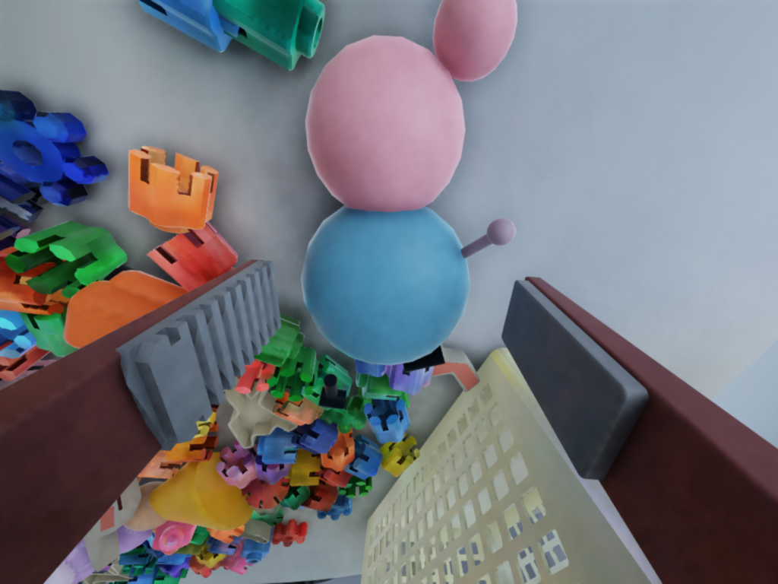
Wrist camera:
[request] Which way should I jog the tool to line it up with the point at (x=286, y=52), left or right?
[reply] Left
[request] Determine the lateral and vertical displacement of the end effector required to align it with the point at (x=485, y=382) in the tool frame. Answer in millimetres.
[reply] Right by 44 millimetres, then down by 60 millimetres
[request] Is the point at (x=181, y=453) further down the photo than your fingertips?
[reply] Yes
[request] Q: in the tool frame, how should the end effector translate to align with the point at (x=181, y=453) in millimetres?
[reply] Left by 95 millimetres, then down by 84 millimetres
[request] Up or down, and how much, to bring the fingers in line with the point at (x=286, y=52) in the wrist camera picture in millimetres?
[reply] Up by 57 millimetres
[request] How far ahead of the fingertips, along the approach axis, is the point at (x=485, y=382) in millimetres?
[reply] ~37 millimetres
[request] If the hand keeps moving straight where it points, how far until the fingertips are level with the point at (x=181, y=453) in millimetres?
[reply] ~10 millimetres
